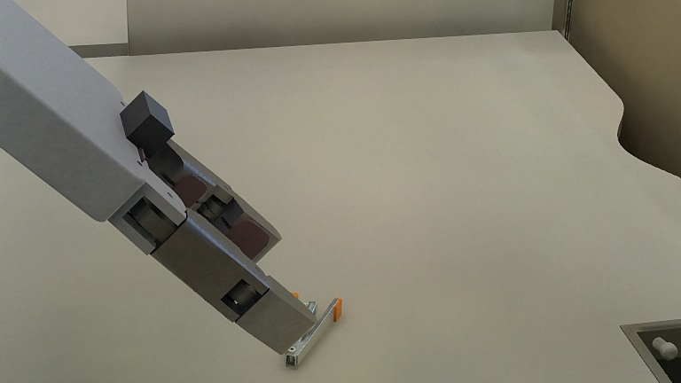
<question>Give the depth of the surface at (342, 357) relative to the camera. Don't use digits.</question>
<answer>One hundred thirty-one centimetres</answer>
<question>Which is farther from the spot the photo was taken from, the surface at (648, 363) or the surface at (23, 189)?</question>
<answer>The surface at (23, 189)</answer>
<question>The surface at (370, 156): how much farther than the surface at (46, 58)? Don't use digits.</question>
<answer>Sixty-seven centimetres</answer>
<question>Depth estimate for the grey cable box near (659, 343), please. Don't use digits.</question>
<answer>One hundred thirty-six centimetres</answer>
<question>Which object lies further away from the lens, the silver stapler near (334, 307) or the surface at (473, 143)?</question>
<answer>The surface at (473, 143)</answer>
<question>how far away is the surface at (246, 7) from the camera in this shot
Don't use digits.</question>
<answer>One hundred eighty-eight centimetres</answer>
